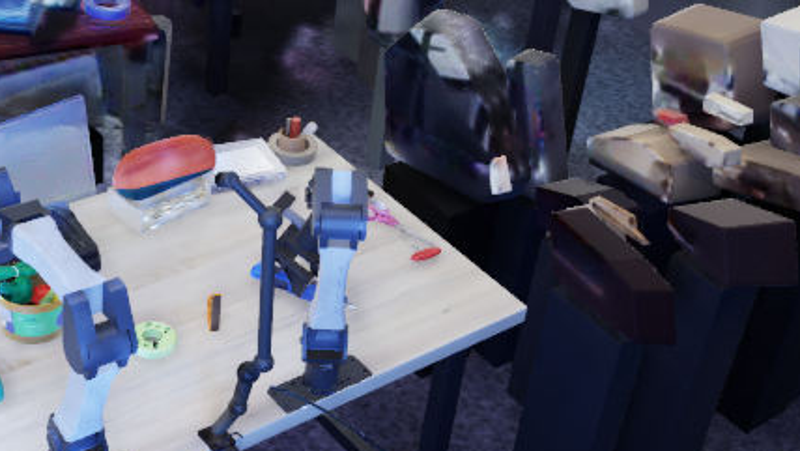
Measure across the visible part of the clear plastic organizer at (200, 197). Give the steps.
Real span ~ 20.9 cm
Opposite edges: (110, 211), (209, 200)
Apparent span = sqrt((209 - 110)**2 + (211 - 200)**2) = 100 px
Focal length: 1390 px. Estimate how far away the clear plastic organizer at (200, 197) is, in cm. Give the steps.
Distance = focal length * real span / apparent span = 1390 * 20.9 / 100 = 290.5 cm
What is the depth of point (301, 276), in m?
2.698
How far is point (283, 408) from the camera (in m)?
2.527
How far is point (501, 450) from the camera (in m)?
3.763
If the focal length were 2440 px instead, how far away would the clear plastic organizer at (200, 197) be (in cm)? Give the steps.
Distance = focal length * real span / apparent span = 2440 * 20.9 / 100 = 510.0 cm
